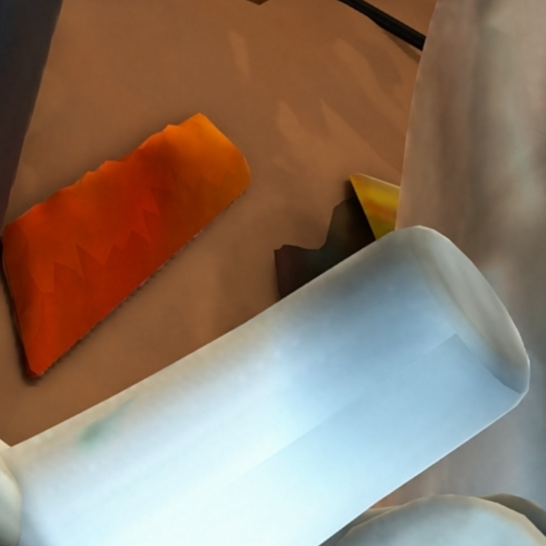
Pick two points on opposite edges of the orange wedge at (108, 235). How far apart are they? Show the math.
Real size ≈ 2.6 cm
Edges: (65, 187), (147, 279)
Size in pixels = √((147 - 65)² + (279 - 187)²) = 123 px
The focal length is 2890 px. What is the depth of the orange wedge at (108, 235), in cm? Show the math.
Depth = focal length × real size / size in pixels = 2890 × 2.6 / 123 = 61.1 cm
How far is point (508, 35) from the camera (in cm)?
57.9
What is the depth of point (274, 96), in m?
0.68
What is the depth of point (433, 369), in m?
0.42
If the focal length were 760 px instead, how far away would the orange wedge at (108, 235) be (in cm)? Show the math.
Depth = focal length × real size / size in pixels = 760 × 2.6 / 123 = 16.1 cm
